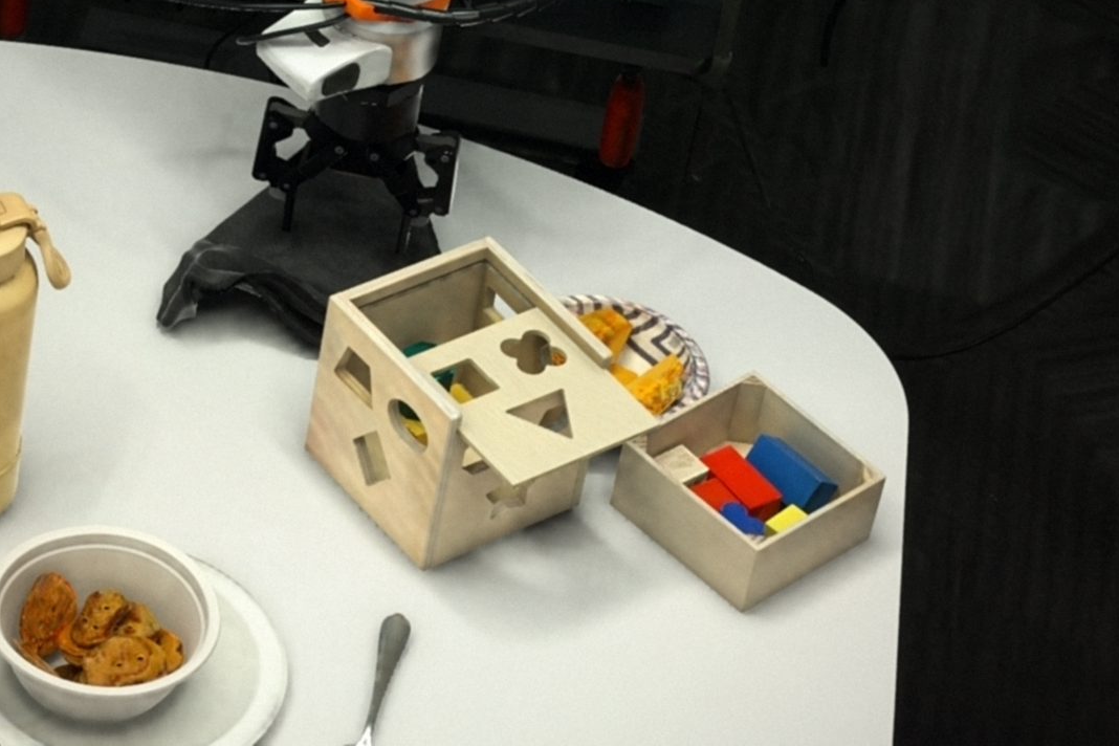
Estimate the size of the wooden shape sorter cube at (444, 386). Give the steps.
True span ≈ 22.0 cm
Edge pixels: (351, 288), (562, 511)
Span in the image = √((562 − 351)² + (511 − 288)²) = 307 px
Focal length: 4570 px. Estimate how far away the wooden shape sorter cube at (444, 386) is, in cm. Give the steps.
Distance from the camera = focal length × true span ÷ span in the image = 4570 × 22.0 ÷ 307 = 327.5 cm
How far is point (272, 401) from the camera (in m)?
3.201
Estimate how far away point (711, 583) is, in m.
3.117
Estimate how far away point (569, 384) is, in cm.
306.3
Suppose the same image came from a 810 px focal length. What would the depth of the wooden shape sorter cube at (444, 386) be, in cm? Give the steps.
Distance from the camera = focal length × true span ÷ span in the image = 810 × 22.0 ÷ 307 = 58.0 cm
